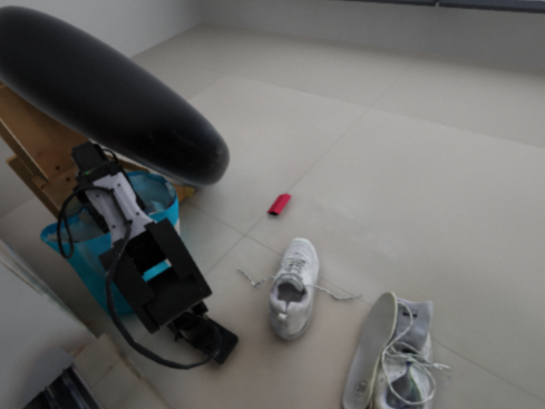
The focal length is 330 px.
Question: Distance from the white sneaker at (410, 395) to the grey insole at (369, 344)? [mm]
Answer: roughly 109 millimetres

Question: The white sneaker at (410, 395) — depth? [mm]
Answer: roughly 594 millimetres

Question: Judge whether the grey insole at (369, 344) lies more than 400 millimetres away from the camera.
Answer: yep

Question: If I'm looking through this camera, how far away is the spot at pixel (341, 55)? [mm]
Answer: roughly 1744 millimetres

Question: How much distance separates the camera from the spot at pixel (519, 161)? [mm]
Answer: roughly 1038 millimetres

Question: camera to the spot at pixel (101, 318) distance pls
[mm]
Answer: roughly 797 millimetres

